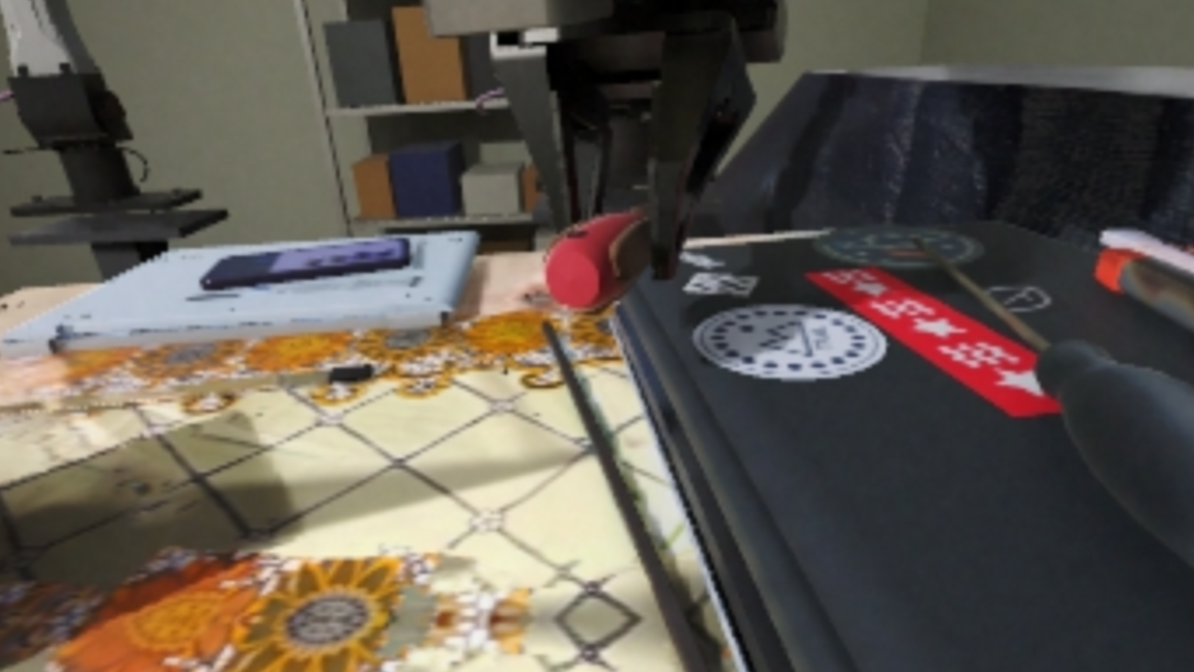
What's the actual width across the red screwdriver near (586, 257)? 2.8 cm.
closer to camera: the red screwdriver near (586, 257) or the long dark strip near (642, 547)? The red screwdriver.
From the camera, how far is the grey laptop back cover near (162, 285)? 53.2 cm.
